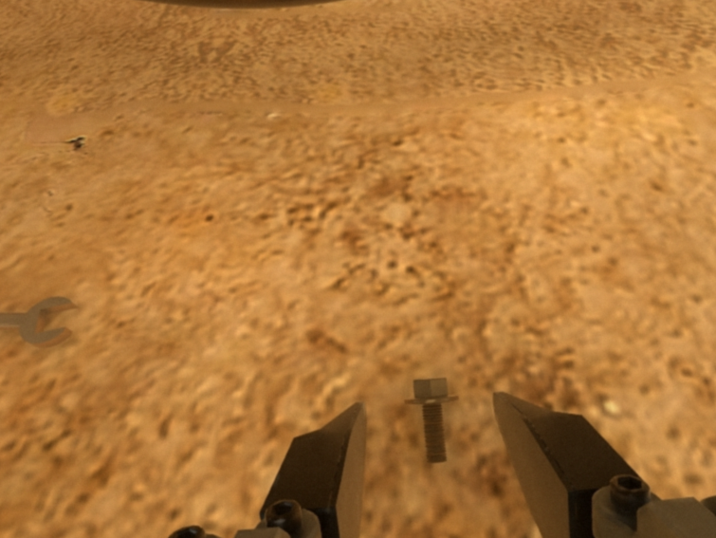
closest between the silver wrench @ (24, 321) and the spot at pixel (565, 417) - The spot at pixel (565, 417)
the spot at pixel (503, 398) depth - 11.8 cm
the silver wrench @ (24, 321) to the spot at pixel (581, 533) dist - 22.6 cm
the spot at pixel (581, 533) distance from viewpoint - 7.0 cm
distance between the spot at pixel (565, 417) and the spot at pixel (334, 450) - 4.9 cm
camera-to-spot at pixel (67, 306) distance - 21.3 cm
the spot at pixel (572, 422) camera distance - 9.1 cm
